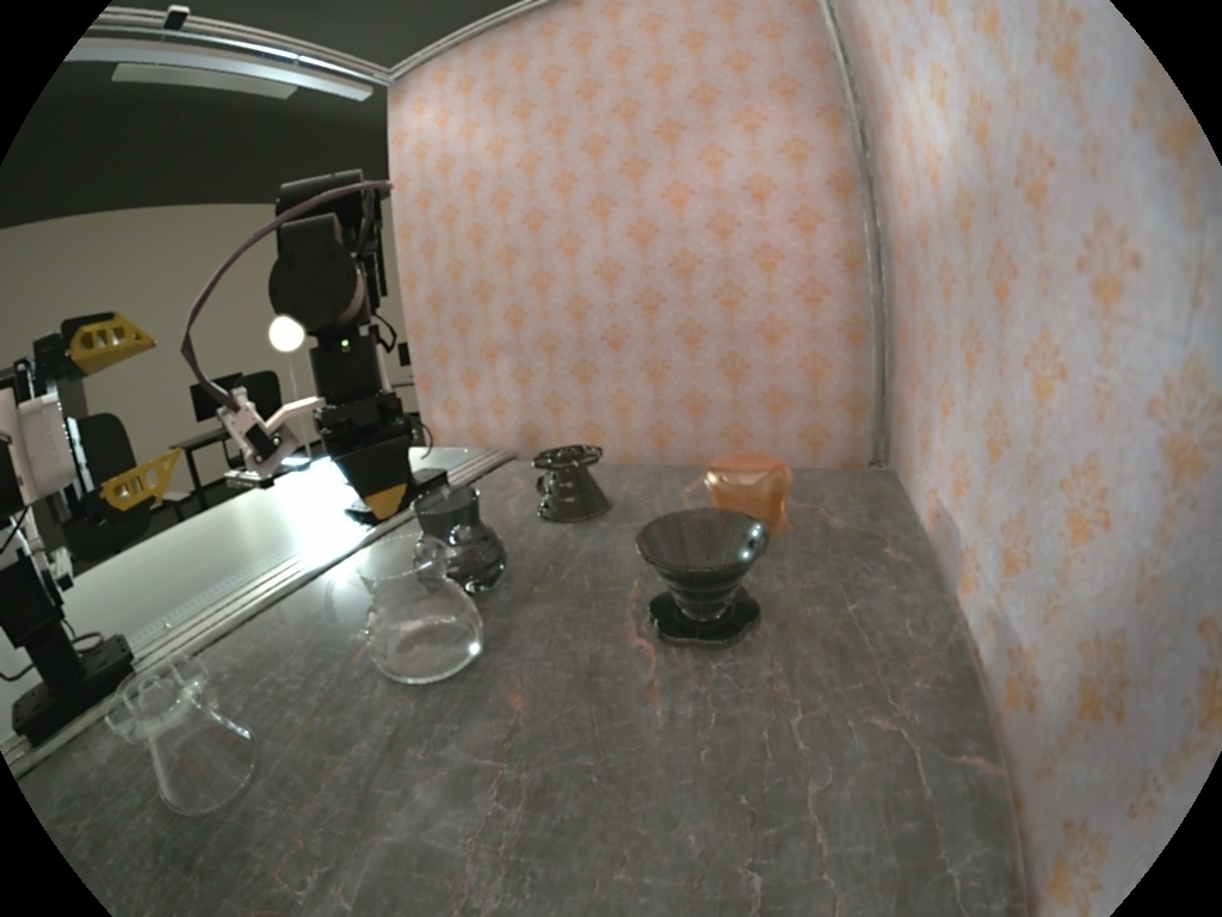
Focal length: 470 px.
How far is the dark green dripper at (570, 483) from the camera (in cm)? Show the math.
True size: about 10.4 cm
Edges: (564, 446), (577, 521)
Apparent size = sqrt((577 - 564)^2 + (521 - 446)^2) = 76 px
Distance = focal length * true size / apparent size = 470 * 10.4 / 76 = 64.3 cm
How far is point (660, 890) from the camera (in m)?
0.161
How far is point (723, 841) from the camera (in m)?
0.185
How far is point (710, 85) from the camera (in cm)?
61.8
